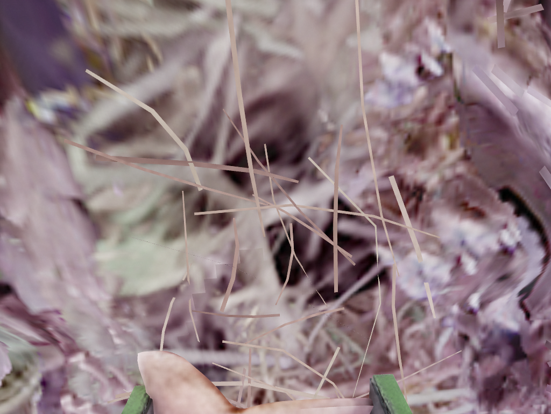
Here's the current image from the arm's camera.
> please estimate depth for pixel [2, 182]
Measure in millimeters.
116 mm
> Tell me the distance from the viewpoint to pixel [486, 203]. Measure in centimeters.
14 cm
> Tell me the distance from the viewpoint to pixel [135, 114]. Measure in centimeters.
13 cm
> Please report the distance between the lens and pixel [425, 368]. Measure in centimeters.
20 cm
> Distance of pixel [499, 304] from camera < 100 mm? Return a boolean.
False
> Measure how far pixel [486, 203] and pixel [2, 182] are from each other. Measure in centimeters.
17 cm
